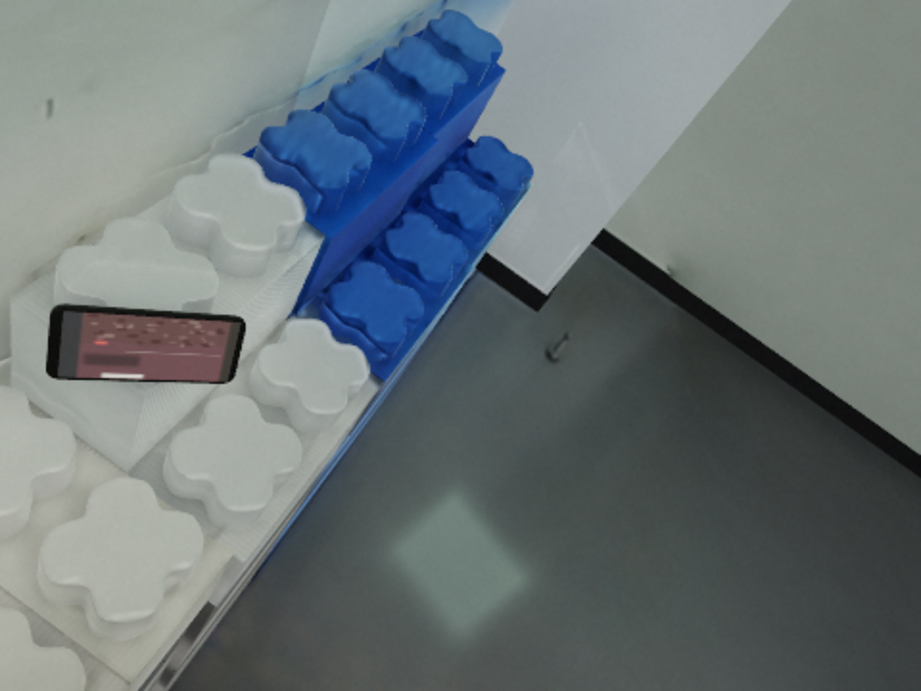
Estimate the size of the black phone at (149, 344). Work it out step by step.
Actual size: about 15.5 cm
Endpoints: (48, 341), (241, 347)
Size in the image = sqrt((241 - 48)^2 + (347 - 341)^2) = 193 px
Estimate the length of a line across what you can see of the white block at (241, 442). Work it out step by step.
Actual size: about 15.3 cm
Endpoints: (197, 408), (304, 491)
Size in the image = sqrt((304 - 197)^2 + (491 - 408)^2) = 135 px
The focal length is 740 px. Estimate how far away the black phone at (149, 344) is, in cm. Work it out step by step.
Distance from the camera = focal length * actual size / size in the image = 740 * 15.5 / 193 = 59.4 cm
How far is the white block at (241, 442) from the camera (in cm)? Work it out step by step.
Distance from the camera = focal length * actual size / size in the image = 740 * 15.3 / 135 = 83.9 cm
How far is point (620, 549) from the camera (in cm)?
193.3
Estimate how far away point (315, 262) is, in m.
0.888
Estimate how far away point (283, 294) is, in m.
0.858
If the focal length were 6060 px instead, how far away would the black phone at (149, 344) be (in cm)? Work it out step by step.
Distance from the camera = focal length * actual size / size in the image = 6060 * 15.5 / 193 = 486.7 cm
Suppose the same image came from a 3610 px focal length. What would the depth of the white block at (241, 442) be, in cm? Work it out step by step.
Distance from the camera = focal length * actual size / size in the image = 3610 * 15.3 / 135 = 409.1 cm
